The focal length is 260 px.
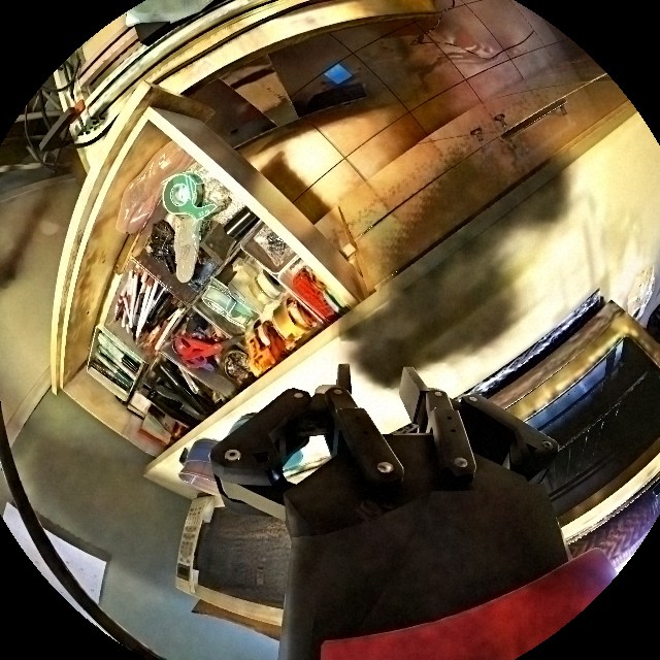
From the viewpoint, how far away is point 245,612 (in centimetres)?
23.1

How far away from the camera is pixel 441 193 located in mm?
329

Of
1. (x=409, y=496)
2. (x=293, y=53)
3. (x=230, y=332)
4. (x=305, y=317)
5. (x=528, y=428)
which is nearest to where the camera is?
(x=409, y=496)

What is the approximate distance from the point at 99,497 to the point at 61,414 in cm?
26.5

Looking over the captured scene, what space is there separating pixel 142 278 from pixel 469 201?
0.542 metres

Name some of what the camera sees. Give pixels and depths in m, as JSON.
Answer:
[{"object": "open wooden drawer", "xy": [103, 186], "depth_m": 0.211}]

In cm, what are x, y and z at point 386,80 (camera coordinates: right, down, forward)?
(22.9, -101.7, 69.9)

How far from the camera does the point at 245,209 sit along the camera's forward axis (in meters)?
0.330

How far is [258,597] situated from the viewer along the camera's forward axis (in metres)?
0.246

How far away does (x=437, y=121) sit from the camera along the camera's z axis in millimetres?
792

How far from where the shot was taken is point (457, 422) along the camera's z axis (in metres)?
0.090

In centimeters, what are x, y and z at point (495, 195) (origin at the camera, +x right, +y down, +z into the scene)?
(18.7, -15.2, 22.5)

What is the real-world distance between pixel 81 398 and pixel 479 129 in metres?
1.176

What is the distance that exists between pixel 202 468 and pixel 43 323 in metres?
0.828

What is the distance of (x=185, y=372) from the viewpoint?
510 mm

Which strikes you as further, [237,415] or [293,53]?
[293,53]

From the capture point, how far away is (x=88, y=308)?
39.6 cm
